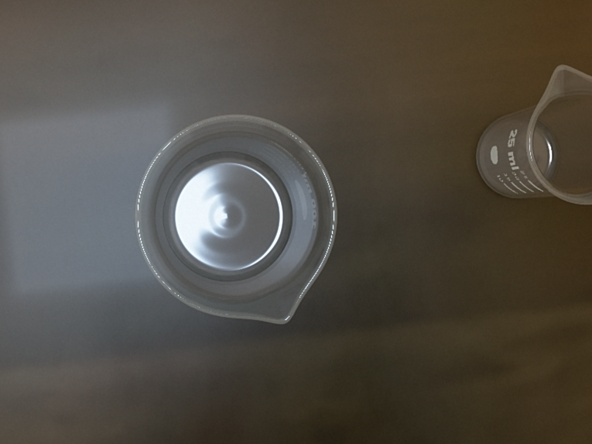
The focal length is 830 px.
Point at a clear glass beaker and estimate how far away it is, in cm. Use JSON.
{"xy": [242, 219], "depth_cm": 31.2}
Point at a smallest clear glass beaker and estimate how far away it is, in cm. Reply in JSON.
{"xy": [553, 136], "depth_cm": 31.3}
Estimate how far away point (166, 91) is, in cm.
31.2
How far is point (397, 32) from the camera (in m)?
0.314
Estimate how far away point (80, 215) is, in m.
0.313
